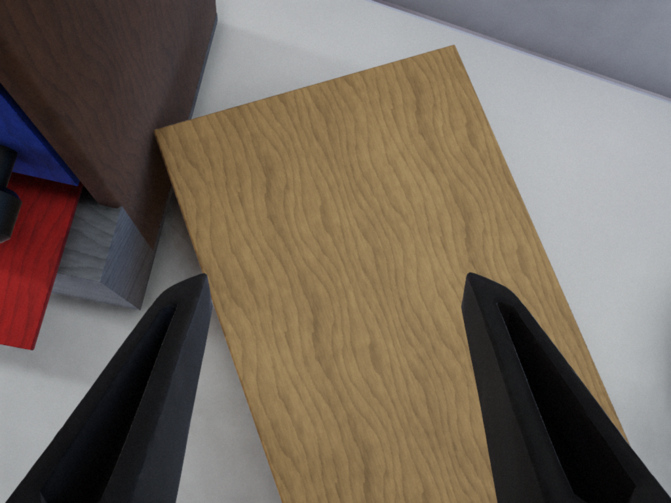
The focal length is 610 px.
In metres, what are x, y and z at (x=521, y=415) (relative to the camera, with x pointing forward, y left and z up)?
(0.084, -0.025, -0.022)

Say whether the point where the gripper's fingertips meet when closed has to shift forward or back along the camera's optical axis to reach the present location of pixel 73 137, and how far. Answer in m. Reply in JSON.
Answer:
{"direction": "forward", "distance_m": 0.057}

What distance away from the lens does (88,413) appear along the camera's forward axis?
3.37 inches

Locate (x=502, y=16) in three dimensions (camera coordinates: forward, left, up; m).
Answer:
(0.377, -0.102, 0.144)

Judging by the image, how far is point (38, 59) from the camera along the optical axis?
14.3 centimetres

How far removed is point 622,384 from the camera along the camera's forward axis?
36.0cm

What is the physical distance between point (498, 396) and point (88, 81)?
0.484 feet

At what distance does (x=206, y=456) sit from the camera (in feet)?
1.05

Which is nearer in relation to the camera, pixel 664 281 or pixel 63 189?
pixel 63 189

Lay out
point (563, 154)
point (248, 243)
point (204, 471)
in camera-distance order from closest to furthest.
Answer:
point (248, 243) → point (204, 471) → point (563, 154)

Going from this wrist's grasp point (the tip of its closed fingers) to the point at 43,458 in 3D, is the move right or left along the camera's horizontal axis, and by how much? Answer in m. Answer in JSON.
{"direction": "left", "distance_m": 0.037}

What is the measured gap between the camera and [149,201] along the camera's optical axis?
29.2 cm

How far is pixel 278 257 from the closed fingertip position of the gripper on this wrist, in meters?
0.15

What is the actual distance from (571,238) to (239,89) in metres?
0.22

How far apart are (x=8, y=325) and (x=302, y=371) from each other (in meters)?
0.11

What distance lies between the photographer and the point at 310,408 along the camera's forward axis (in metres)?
0.25

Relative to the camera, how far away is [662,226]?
0.39m

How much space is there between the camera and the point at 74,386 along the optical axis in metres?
0.32

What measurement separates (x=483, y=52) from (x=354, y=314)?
22.0 cm

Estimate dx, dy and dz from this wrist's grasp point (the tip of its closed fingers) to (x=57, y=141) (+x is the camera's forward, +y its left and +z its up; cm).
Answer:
(5.9, 8.1, 4.1)

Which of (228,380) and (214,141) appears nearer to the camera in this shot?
(214,141)

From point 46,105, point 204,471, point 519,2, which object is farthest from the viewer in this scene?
point 519,2

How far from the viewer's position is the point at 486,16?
1.248 ft

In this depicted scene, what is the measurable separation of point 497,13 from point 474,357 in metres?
0.32

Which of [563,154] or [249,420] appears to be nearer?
[249,420]

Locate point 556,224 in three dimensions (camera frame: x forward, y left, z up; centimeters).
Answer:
(37.6, -13.5, 1.6)

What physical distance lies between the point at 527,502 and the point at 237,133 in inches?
8.81
